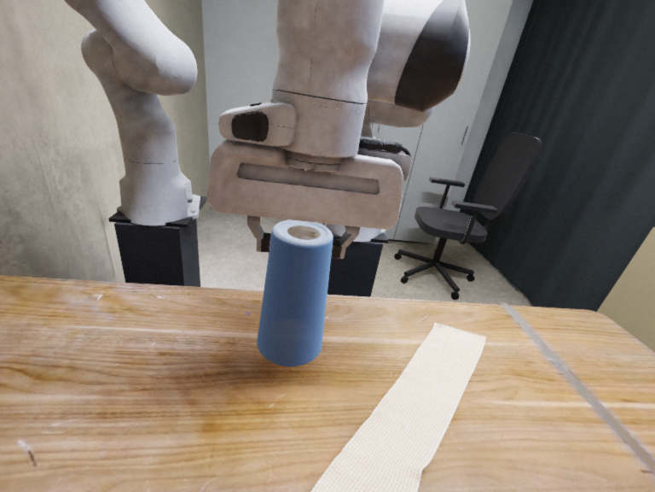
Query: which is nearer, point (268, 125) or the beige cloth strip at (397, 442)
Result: point (268, 125)
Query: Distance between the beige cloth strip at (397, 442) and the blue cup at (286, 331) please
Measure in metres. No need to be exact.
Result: 0.17
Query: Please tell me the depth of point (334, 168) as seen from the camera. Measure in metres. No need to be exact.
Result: 0.30
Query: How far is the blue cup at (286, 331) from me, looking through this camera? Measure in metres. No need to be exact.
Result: 0.37
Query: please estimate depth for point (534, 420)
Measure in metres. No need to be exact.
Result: 0.39
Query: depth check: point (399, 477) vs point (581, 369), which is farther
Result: point (581, 369)
